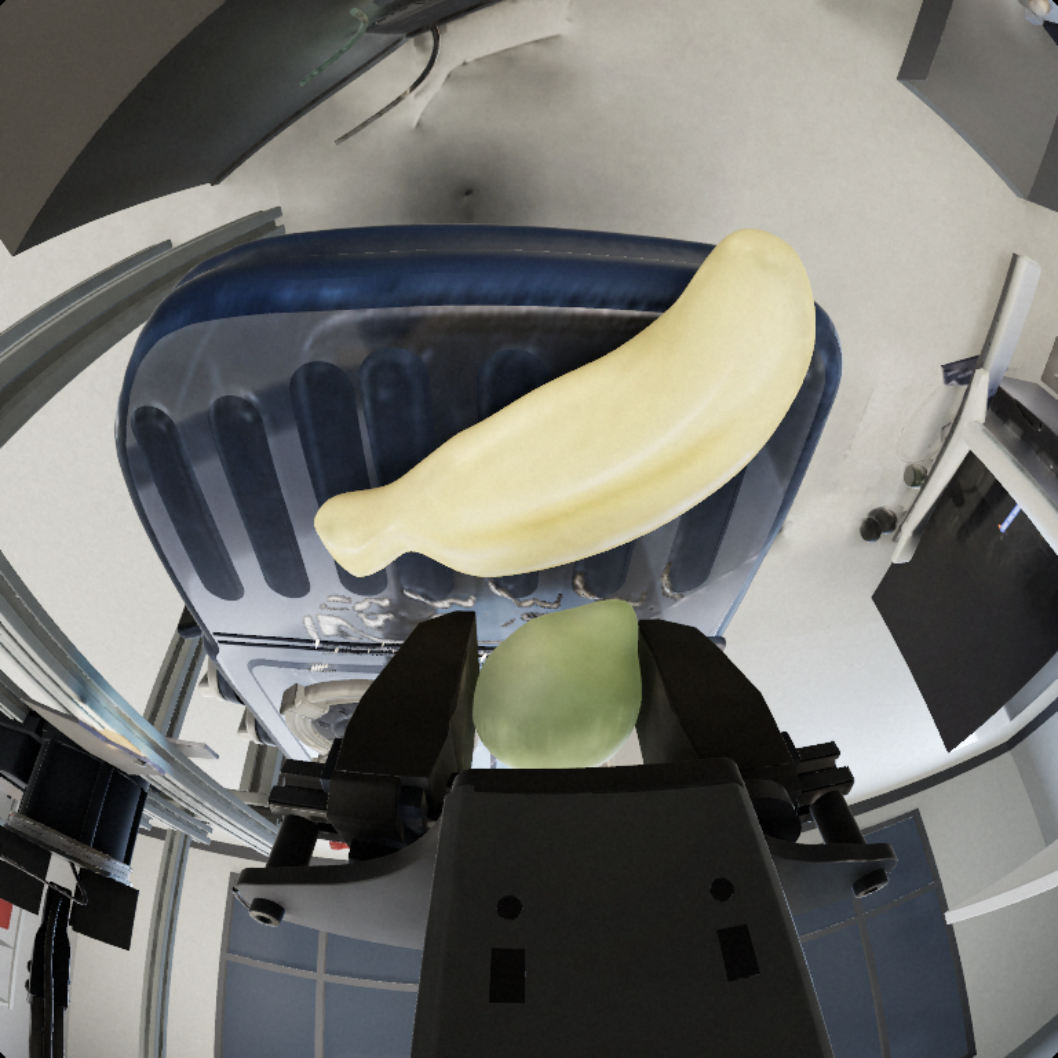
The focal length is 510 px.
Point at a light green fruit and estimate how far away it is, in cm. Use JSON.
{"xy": [529, 693], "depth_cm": 9.1}
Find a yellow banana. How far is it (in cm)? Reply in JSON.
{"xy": [539, 455], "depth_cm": 8.1}
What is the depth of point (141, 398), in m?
0.092
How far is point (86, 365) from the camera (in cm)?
22.3
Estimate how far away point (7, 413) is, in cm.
16.2
